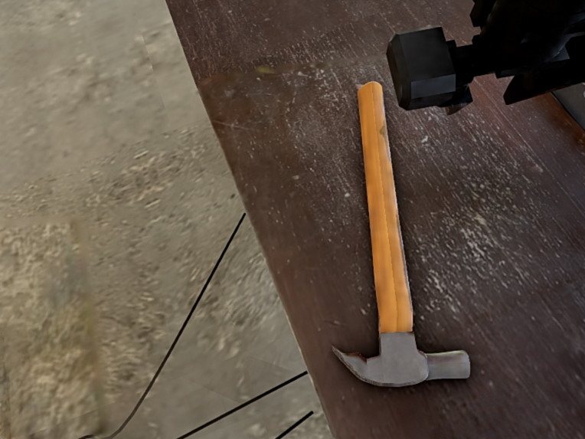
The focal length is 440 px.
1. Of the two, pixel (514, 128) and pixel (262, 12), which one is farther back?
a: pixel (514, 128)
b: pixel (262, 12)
b
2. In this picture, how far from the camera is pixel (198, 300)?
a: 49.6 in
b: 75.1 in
a
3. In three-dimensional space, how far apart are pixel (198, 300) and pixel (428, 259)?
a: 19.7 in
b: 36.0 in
b
